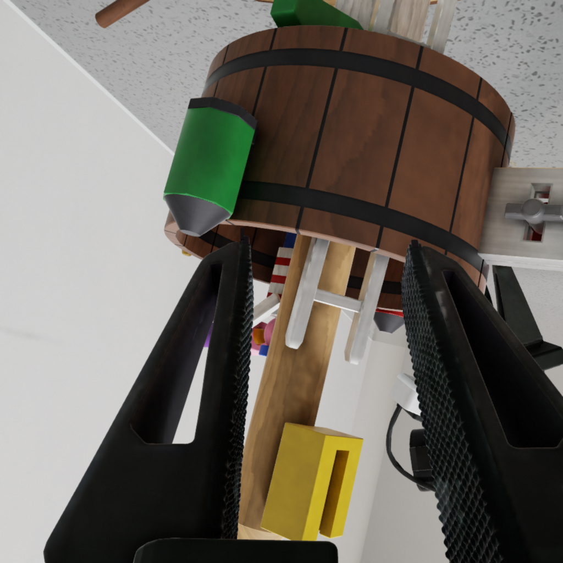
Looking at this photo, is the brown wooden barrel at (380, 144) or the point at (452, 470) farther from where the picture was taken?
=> brown wooden barrel at (380, 144)
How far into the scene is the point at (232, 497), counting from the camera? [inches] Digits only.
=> 3.1
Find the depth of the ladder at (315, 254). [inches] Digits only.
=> 6.5
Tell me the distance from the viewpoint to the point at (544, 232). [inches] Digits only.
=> 6.2
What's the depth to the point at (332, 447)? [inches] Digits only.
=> 6.7
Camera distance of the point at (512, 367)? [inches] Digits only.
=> 3.6
